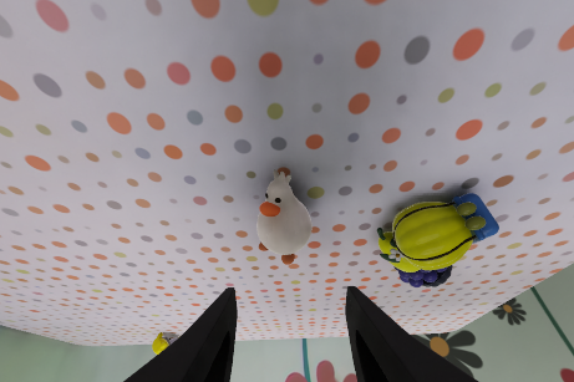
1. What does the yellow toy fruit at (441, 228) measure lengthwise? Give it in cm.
Approx. 4.4cm
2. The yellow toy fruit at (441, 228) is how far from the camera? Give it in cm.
Approx. 12.7cm
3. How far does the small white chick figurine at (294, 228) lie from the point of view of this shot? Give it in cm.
Approx. 12.4cm
